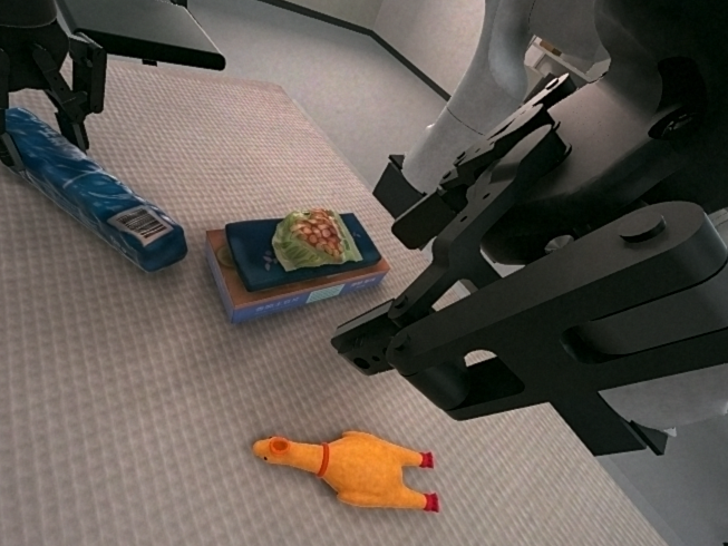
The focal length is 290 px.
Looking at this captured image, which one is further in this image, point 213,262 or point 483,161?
point 213,262

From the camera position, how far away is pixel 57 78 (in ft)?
0.761

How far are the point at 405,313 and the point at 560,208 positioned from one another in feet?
0.146

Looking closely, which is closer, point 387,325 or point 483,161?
point 387,325

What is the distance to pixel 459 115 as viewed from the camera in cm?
53.3

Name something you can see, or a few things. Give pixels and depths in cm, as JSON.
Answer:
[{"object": "long blue snack package", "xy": [95, 198], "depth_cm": 24.6}, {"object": "dark blue case", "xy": [244, 244], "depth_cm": 28.1}, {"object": "snack box", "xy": [229, 286], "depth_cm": 26.5}, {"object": "green snack bag", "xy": [310, 230], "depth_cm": 30.1}, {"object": "orange rubber chicken", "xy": [357, 461], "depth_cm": 22.1}]

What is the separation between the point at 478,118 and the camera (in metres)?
0.523

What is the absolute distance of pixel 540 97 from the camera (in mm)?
138

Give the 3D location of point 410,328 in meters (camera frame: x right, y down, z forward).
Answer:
(0.011, 0.014, 0.075)

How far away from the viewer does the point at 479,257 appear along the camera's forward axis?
84 mm

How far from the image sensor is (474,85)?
0.505 m

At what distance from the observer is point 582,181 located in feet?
0.227

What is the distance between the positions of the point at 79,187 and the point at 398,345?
33.2 centimetres

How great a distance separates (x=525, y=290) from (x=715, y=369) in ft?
1.714

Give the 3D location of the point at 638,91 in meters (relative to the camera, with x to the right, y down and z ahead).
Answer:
(0.066, -0.044, 0.076)

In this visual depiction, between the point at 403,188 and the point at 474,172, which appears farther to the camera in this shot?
the point at 403,188

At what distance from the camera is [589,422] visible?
0.479 metres

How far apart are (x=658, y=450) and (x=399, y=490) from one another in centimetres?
44.0
